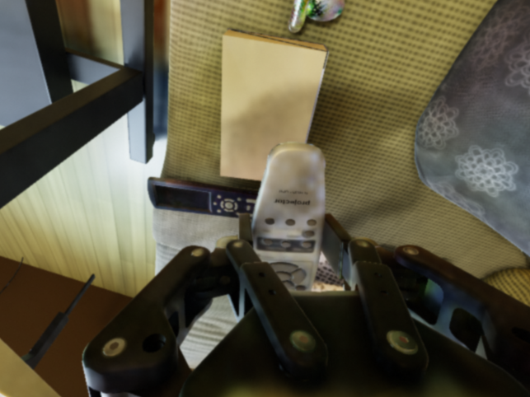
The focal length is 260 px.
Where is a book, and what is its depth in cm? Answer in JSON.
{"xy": [265, 76], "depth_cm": 27.0}
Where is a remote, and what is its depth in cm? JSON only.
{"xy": [164, 196], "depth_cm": 41.0}
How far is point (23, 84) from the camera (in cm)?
70.4
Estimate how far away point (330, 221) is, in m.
0.149
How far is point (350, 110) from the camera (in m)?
0.323
